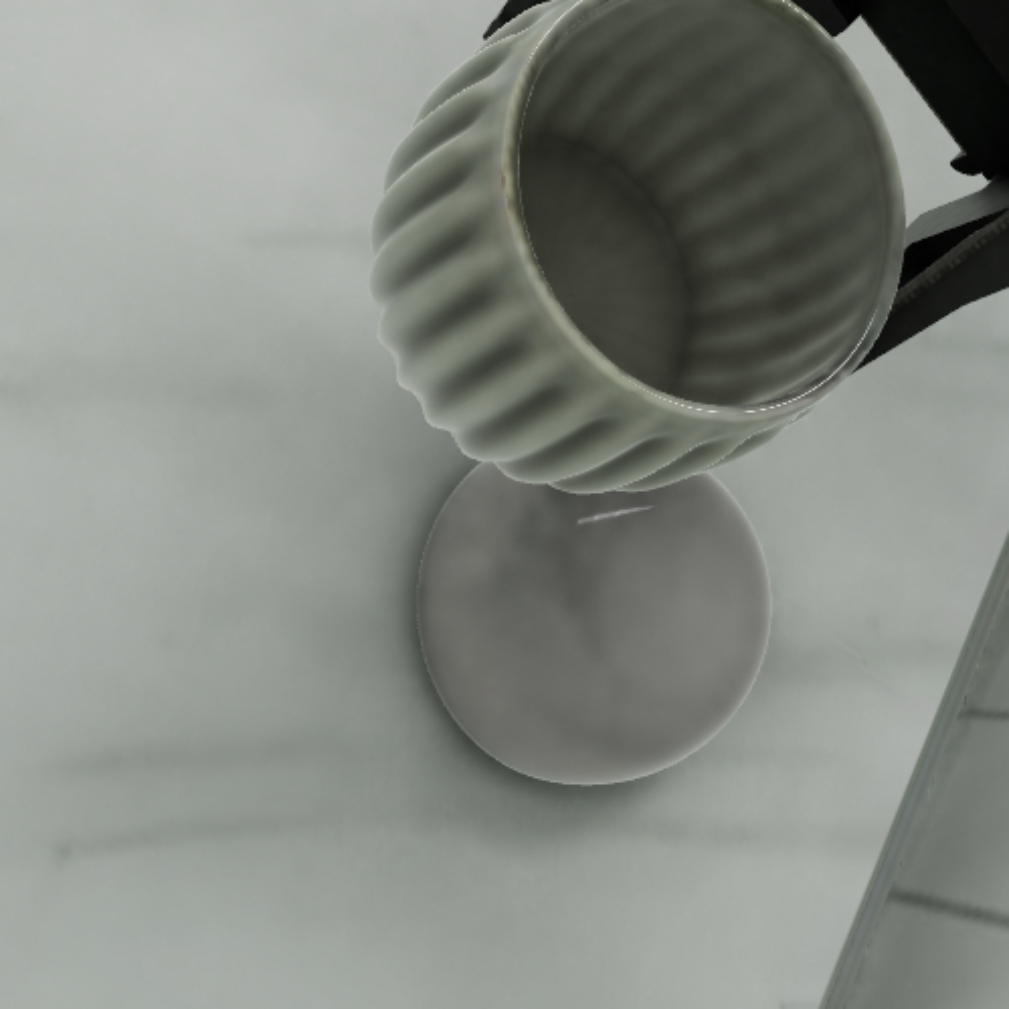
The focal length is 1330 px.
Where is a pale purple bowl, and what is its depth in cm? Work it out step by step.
Pixel: (648, 631)
Opposite edges: (416, 617), (770, 634)
Size in pixels = √((770 - 416)² + (634 - 617)²) = 354 px
Actual size ≈ 10.6 cm
Distance = focal length · actual size / size in pixels = 1330 · 10.6 / 354 = 39.8 cm
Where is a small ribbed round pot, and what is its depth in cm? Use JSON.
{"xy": [696, 146], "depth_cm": 29.6}
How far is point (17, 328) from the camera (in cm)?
36.8
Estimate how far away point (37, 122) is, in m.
0.37
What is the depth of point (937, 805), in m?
0.54
